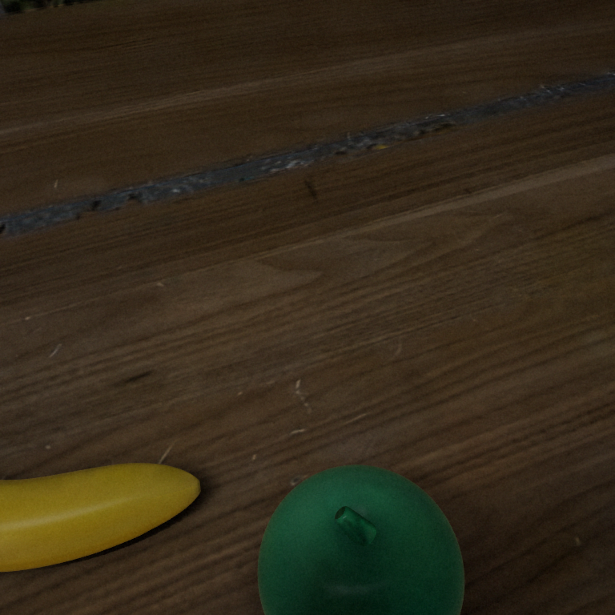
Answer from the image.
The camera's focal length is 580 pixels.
Which is further off, the point at [279, 27] or the yellow toy banana at [30, 512]?
Farther: the point at [279, 27]
how much further is the point at [576, 154] than the point at [153, 601] from the cam
The point at [576, 154] sits 6.6 inches further back.
Is the point at [355, 300] at less than 26 inches from the camera? Return a boolean.
true
If I'm looking through this camera, how far away is the point at [398, 412]?
Roughly 11.4 inches from the viewpoint.
Taking 10 inches as the threshold, is the point at [488, 270] beyond it from the camera? Return a boolean.
true
what is distance of the point at [26, 591] to the camera
9.5 inches from the camera.
How far does the point at [488, 270] sit from the yellow toy banana at [30, 512]?
Just about 10.5 inches.
